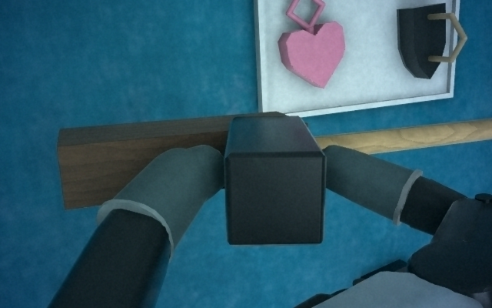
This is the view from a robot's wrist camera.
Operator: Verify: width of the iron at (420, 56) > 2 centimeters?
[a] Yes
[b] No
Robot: a
